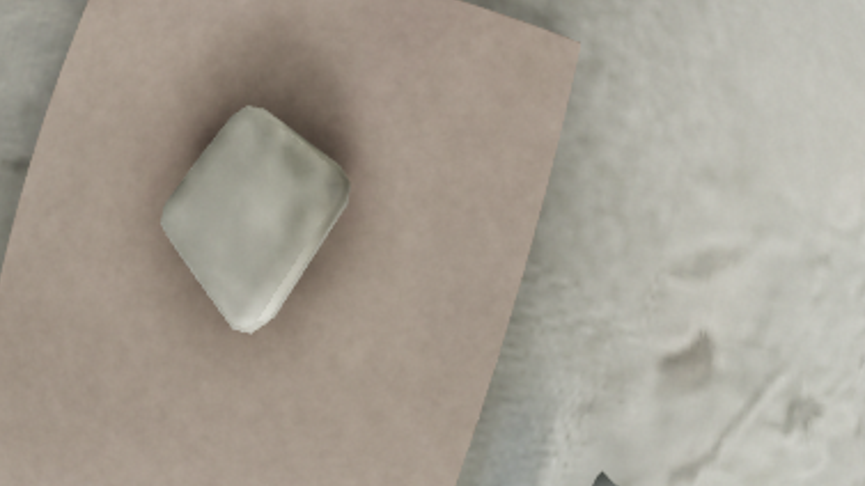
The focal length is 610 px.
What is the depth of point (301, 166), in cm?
9.3
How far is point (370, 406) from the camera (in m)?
0.111
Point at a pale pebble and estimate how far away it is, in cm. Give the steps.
Location: (255, 173)
Edges: (201, 284), (307, 142)
Size in the image = sqrt((307 - 201)^2 + (284 - 142)^2) = 177 px
True size: about 2.8 cm
Depth = focal length * true size / size in the image = 610 * 2.8 / 177 = 9.6 cm
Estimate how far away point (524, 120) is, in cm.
10.9
